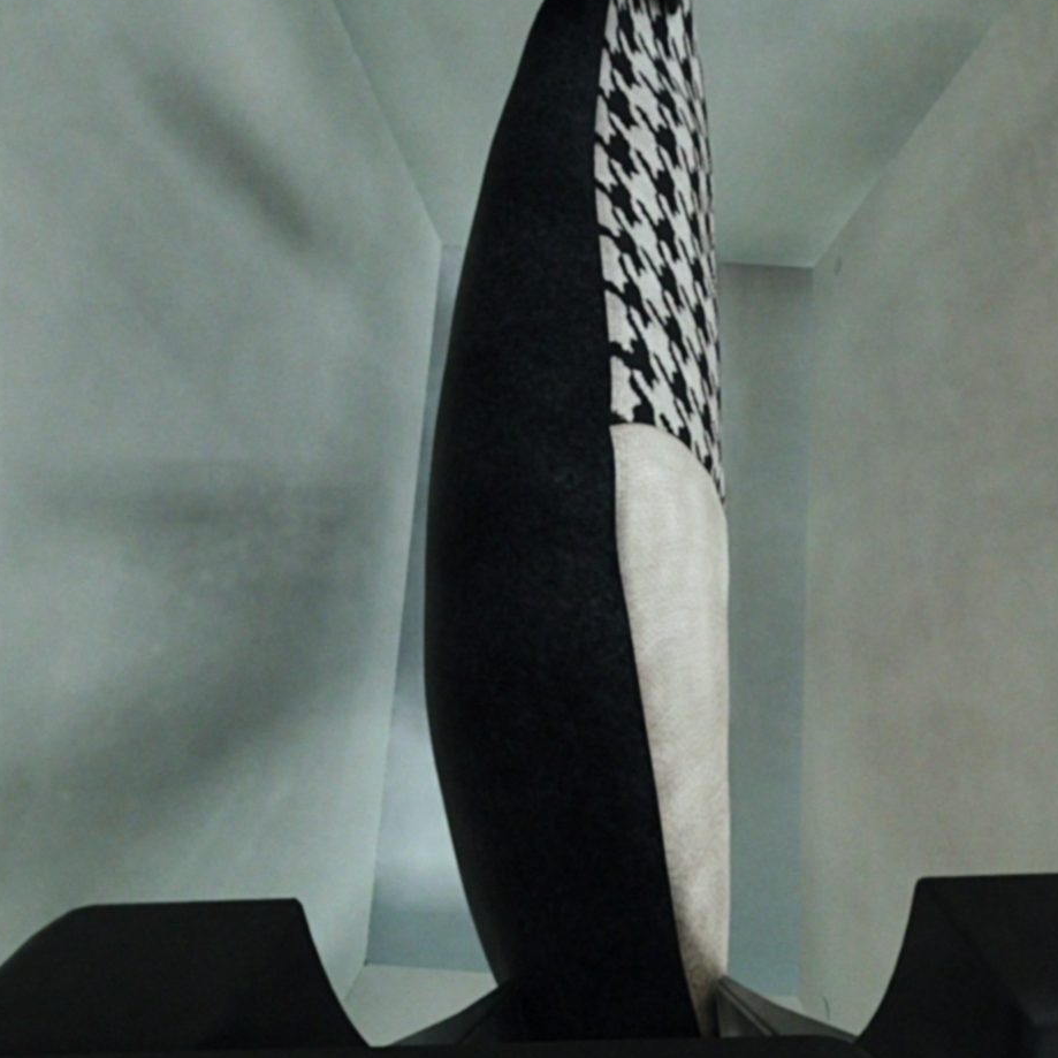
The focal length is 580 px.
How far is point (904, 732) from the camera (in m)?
0.410
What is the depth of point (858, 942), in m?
0.454
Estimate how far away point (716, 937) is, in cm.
12.0
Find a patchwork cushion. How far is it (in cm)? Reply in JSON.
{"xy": [578, 900], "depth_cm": 11.3}
